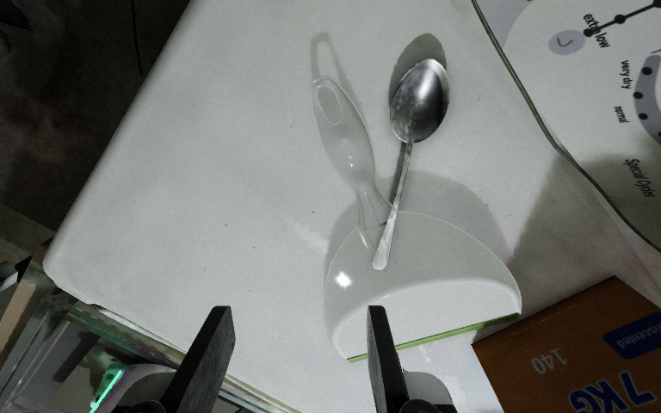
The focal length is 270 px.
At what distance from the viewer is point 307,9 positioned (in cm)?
17.7

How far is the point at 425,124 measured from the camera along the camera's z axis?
0.203m

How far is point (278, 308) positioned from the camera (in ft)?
0.974

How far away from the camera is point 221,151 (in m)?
0.220

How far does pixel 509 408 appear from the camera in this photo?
0.252 meters

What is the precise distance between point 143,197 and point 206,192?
0.194 feet

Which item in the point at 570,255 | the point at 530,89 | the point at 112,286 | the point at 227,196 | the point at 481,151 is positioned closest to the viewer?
the point at 530,89

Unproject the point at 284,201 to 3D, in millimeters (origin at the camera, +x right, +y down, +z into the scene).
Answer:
(-41, -4, 239)

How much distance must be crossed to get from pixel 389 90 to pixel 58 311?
0.593 m

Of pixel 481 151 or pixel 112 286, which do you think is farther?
pixel 112 286

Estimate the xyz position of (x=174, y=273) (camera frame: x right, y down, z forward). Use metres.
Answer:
(-0.162, 0.069, 0.277)

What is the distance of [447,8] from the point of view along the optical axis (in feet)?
0.577

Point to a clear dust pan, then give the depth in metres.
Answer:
(462, 296), 0.222 metres

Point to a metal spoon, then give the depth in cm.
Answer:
(415, 99), 19.8 cm

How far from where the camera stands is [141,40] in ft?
3.274

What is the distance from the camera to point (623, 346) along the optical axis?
0.229m

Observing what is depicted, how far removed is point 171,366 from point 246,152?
487 millimetres

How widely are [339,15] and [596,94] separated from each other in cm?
15.9

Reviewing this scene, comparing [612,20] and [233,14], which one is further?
[233,14]
